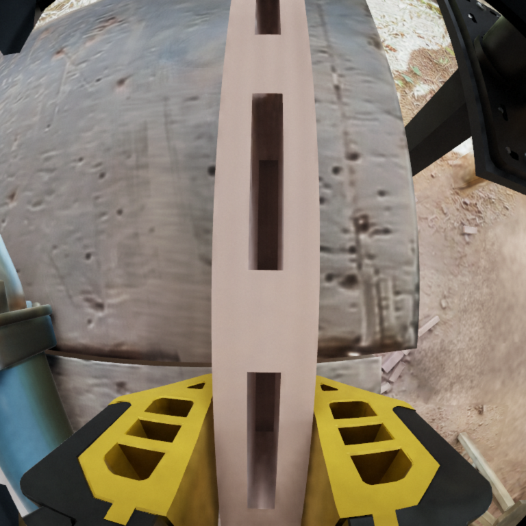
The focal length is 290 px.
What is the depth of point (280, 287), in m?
0.06
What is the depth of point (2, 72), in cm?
16.4
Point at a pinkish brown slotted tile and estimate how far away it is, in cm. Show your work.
Pixel: (274, 59)
Endpoints: (211, 262), (319, 262)
Size in pixels = 319 - 211 = 108 px
True size: about 2.3 cm
Depth = focal length * true size / size in pixels = 290 * 2.3 / 108 = 6.2 cm
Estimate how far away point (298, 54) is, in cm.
6.2
